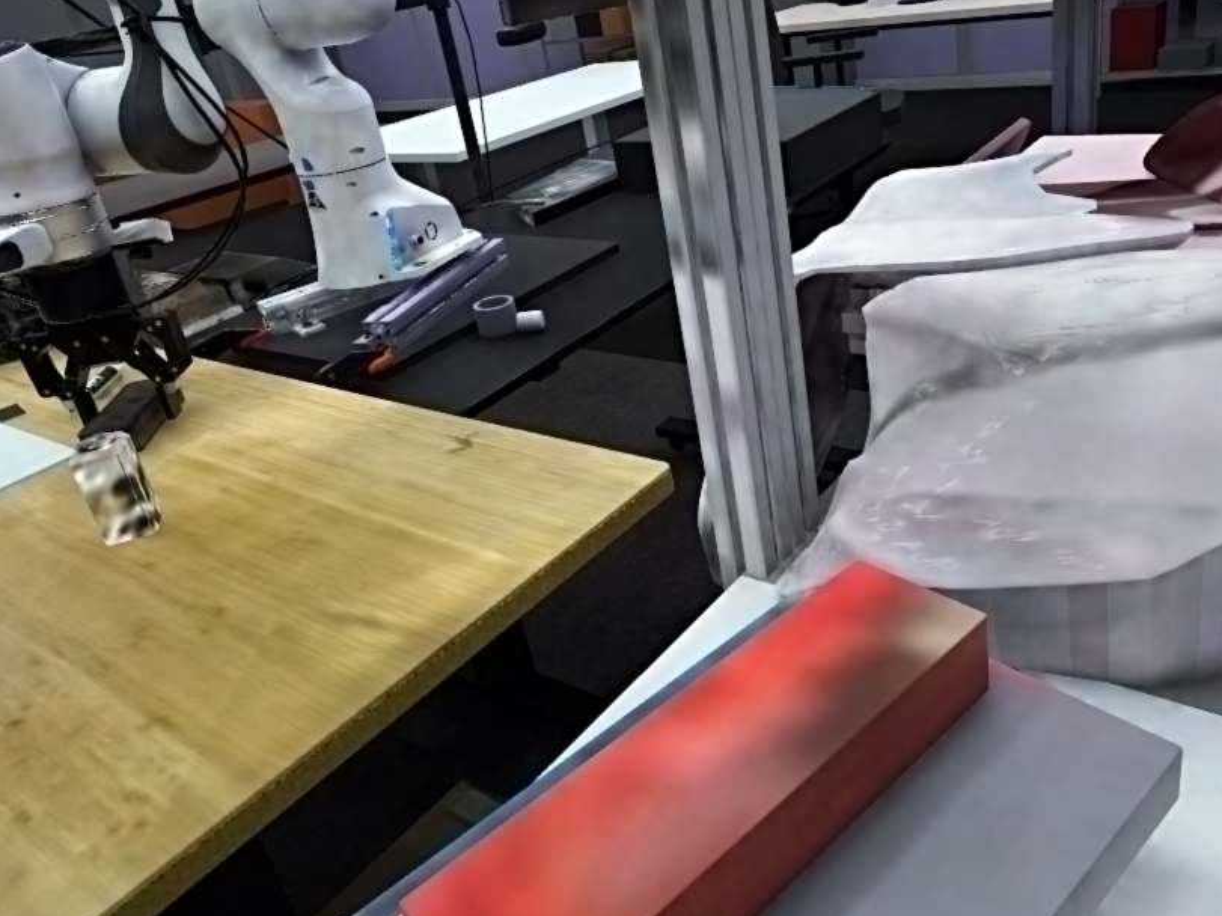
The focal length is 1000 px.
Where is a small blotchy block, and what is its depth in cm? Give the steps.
Location: (122, 481)
Endpoints: (92, 435), (137, 537)
Span in pixels = √((137 - 92)² + (537 - 435)²) = 111 px
Physical span ≈ 8.6 cm
Depth = focal length × physical span / span in pixels = 1000 × 8.6 / 111 = 77.5 cm
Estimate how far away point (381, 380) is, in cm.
115.1
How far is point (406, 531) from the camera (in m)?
0.735
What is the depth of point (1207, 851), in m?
0.461
